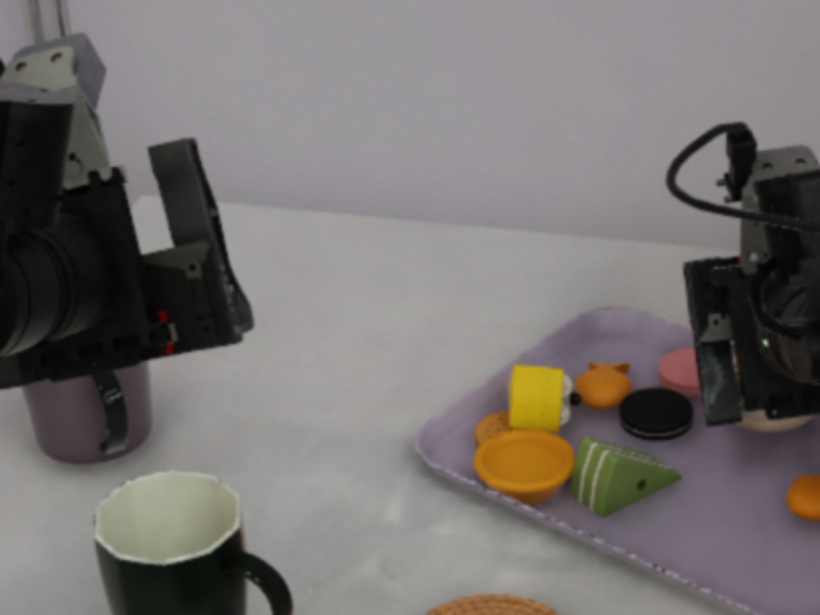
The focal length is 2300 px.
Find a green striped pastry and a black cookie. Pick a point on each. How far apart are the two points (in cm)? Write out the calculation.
Green striped pastry: pixel (599, 465), depth ~ 140.8 cm
Black cookie: pixel (648, 416), depth ~ 147.9 cm
Offset in the image plane ~ 5.1 cm
Depth offset = 147.9 - 140.8 = 7.1 cm
Straight-line distance = sqrt(offset in the image plane**2 + depth offset**2) = sqrt(5.1**2 + 7.1**2) = 8.7 cm
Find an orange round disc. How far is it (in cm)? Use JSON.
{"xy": [534, 463], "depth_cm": 143.5}
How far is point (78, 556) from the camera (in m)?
1.448
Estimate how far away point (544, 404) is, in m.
1.476
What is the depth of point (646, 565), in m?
1.347
